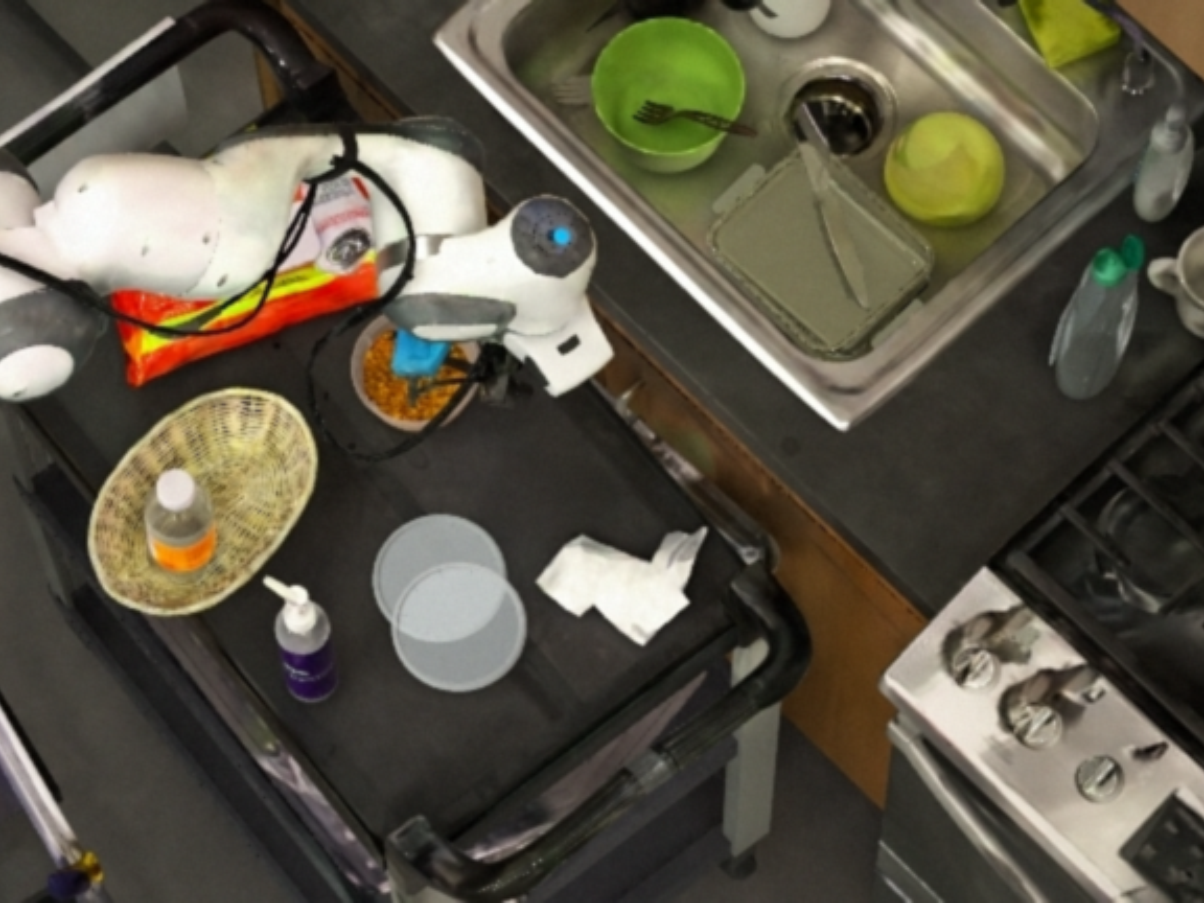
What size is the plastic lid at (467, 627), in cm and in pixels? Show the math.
True size ~ 11.9 cm
Edges: (391, 627), (526, 627)
Size in the image = 526 - 391 = 135 px
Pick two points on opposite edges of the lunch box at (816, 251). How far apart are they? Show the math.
True size ~ 15.3 cm
Edges: (765, 304), (873, 192)
Size in the image = sqrt((873 - 765)**2 + (304 - 192)**2) = 156 px
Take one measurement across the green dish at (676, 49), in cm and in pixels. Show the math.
True size ~ 14.4 cm
Edges: (614, 143), (720, 37)
Size in the image = sqrt((720 - 614)**2 + (143 - 37)**2) = 150 px
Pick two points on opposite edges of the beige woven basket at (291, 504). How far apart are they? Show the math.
True size ~ 23.9 cm
Edges: (109, 595), (296, 407)
Size in the image = sqrt((296 - 109)**2 + (595 - 407)**2) = 265 px
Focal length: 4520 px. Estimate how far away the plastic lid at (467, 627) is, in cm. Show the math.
Depth = focal length * true size / size in the image = 4520 * 11.9 / 135 = 398.4 cm
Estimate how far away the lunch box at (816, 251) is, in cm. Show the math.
Depth = focal length * true size / size in the image = 4520 * 15.3 / 156 = 443.3 cm
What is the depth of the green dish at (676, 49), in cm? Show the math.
Depth = focal length * true size / size in the image = 4520 * 14.4 / 150 = 433.9 cm
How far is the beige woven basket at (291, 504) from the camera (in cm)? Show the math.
Depth = focal length * true size / size in the image = 4520 * 23.9 / 265 = 407.7 cm
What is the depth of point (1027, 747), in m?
3.858
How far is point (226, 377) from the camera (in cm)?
411.7
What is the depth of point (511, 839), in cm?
423.6
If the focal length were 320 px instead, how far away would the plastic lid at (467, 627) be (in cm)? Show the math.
Depth = focal length * true size / size in the image = 320 * 11.9 / 135 = 28.2 cm
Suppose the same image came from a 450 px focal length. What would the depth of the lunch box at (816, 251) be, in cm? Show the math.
Depth = focal length * true size / size in the image = 450 * 15.3 / 156 = 44.1 cm
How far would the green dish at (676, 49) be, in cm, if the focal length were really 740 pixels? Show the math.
Depth = focal length * true size / size in the image = 740 * 14.4 / 150 = 71.0 cm
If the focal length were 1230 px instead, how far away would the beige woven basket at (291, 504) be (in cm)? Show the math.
Depth = focal length * true size / size in the image = 1230 * 23.9 / 265 = 110.9 cm
